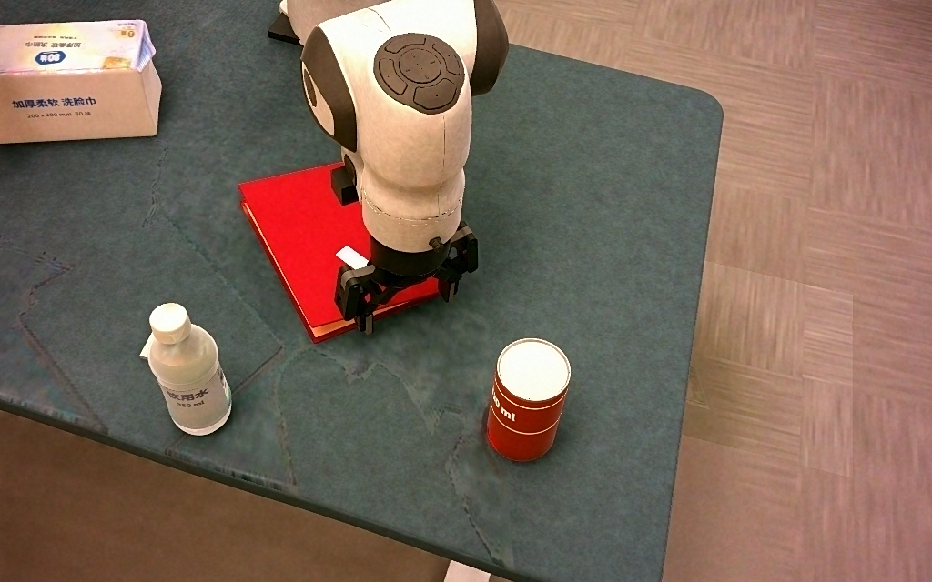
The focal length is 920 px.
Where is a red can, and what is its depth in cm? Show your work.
Location: (517, 436)
Edges: (492, 391), (562, 408)
Span in pixels = √((562 - 492)² + (408 - 391)²) = 72 px
Physical span ≈ 6.4 cm
Distance = focal length · physical span / span in pixels = 920 · 6.4 / 72 = 81.8 cm
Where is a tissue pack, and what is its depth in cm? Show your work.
Location: (112, 61)
Edges: (77, 22), (82, 138)
Span in pixels = √((82 - 77)² + (138 - 22)²) = 116 px
Physical span ≈ 13.5 cm
Distance = focal length · physical span / span in pixels = 920 · 13.5 / 116 = 107.1 cm
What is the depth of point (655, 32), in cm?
251.4
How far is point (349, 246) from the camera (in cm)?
99.9
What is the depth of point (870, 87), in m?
2.420
